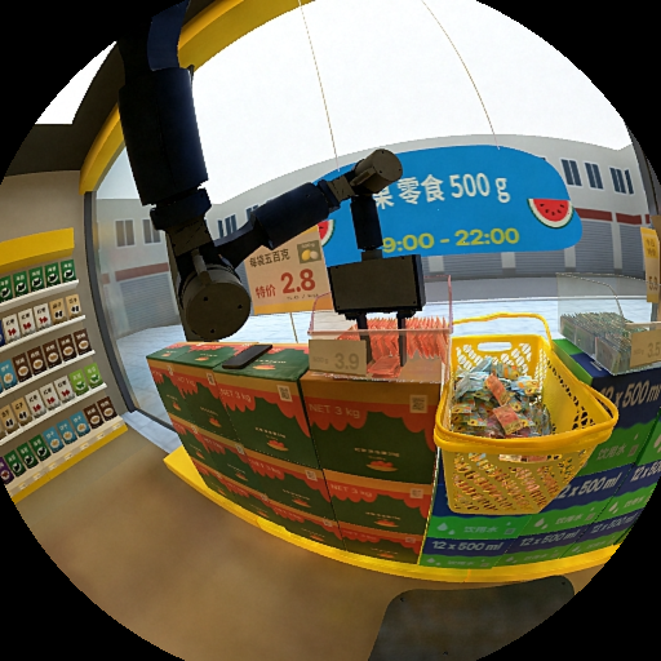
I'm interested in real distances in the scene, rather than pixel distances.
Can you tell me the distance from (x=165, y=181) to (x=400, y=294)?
0.333 meters

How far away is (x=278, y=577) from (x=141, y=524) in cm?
90.5

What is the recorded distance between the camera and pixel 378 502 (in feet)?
1.763

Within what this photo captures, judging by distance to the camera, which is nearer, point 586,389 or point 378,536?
point 586,389

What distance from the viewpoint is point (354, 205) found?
36.0 centimetres

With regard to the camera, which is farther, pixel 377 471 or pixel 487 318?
pixel 487 318

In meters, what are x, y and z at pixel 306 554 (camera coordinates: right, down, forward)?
(-0.105, 0.982, 0.775)

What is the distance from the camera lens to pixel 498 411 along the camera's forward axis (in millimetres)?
468

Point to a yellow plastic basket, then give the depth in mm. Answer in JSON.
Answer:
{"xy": [566, 413], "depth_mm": 314}

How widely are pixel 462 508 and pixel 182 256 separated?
0.582 m

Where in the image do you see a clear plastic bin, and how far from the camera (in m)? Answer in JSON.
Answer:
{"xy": [585, 318], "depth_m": 0.315}

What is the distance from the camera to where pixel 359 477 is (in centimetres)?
53.1

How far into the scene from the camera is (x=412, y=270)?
1.134ft

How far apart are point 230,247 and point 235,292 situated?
97 millimetres

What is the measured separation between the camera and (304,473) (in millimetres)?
613

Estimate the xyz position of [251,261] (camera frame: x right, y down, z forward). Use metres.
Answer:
(-0.253, -0.220, 0.744)

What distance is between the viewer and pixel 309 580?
25.26 inches

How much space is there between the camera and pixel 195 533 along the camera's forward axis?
0.851m

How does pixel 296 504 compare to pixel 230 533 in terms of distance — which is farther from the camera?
pixel 230 533
